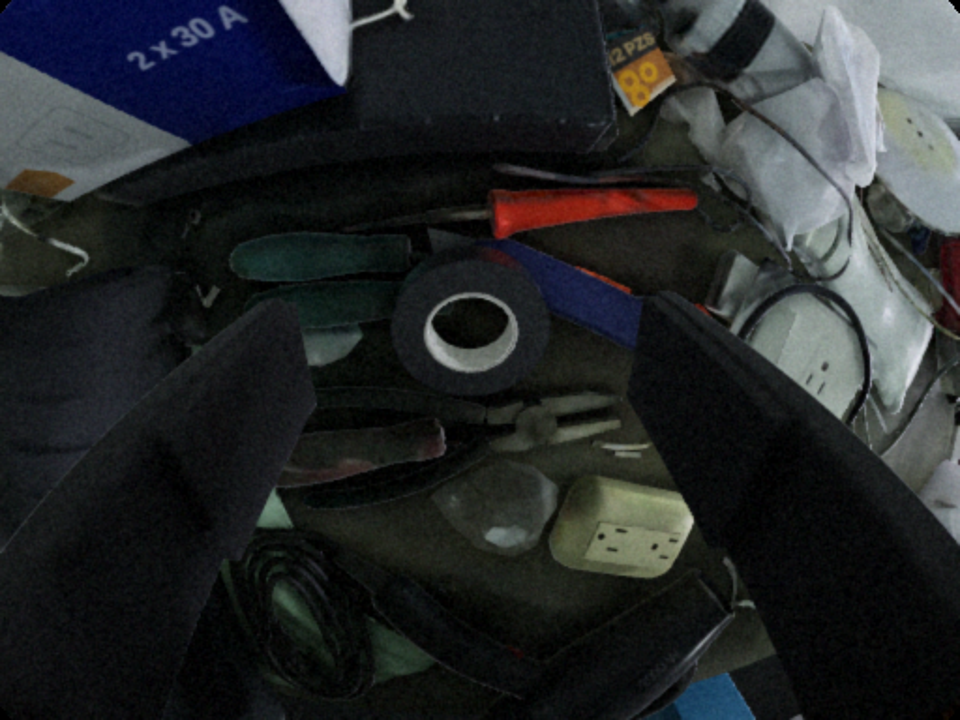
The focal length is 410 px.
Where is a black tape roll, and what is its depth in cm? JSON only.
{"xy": [464, 372], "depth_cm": 21.7}
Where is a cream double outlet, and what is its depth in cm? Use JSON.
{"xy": [655, 537], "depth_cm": 22.7}
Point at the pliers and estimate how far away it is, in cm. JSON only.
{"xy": [531, 419], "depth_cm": 23.5}
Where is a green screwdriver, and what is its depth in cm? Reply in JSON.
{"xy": [289, 255], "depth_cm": 20.3}
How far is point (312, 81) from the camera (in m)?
0.145
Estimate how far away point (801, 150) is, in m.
0.159
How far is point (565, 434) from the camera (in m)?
0.238
